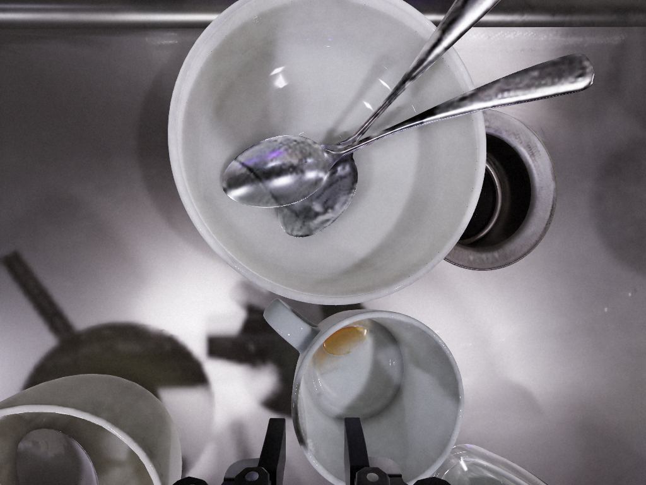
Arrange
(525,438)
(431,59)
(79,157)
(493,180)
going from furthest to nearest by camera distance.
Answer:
(493,180), (525,438), (79,157), (431,59)

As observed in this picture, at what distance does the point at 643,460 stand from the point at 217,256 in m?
0.348

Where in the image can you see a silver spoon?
(452, 29)

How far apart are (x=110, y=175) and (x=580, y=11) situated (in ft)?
1.129

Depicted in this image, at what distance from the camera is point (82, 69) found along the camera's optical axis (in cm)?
22.7

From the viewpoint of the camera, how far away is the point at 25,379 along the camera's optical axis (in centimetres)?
22.0

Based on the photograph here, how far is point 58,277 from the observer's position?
8.82 inches

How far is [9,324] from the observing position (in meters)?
0.219

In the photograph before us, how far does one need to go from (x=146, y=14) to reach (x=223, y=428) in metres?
0.267

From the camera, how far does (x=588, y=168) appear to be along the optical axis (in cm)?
28.2

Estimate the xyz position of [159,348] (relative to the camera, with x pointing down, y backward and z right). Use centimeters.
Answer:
(6.8, -23.4, -10.5)

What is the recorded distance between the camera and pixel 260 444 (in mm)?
242

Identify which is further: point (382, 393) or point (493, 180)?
point (493, 180)

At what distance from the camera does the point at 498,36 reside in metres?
0.261

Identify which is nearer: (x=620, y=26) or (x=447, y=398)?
(x=447, y=398)

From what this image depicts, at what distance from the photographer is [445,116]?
19.9cm

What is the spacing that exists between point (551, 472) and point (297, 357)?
0.669 ft

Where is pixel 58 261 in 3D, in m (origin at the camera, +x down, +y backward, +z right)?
(0.012, -0.224, -0.162)
